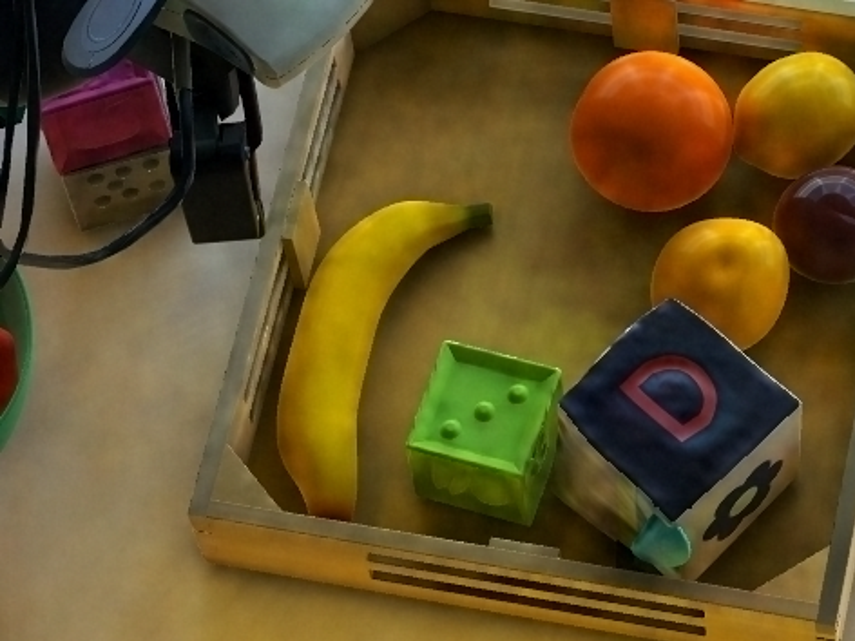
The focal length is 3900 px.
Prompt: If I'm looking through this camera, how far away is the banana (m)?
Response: 1.72

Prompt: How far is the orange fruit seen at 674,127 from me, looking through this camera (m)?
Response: 1.72

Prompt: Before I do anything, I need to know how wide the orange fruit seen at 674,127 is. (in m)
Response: 0.07

